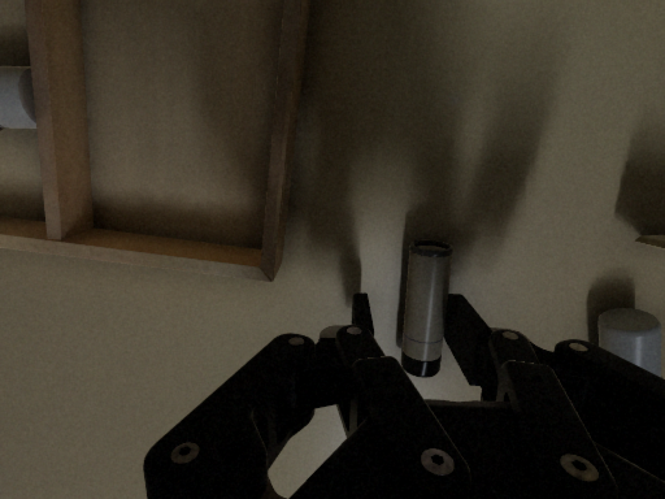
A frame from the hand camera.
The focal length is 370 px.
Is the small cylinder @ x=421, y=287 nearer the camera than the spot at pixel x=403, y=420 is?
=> No
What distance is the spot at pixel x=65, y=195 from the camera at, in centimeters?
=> 14.7 centimeters
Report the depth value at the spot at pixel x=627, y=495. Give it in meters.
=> 0.069 meters
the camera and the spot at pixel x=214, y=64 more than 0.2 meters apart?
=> No
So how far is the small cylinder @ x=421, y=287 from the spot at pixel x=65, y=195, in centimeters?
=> 14.8 centimeters
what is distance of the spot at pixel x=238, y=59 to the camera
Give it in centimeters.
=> 14.7 centimeters
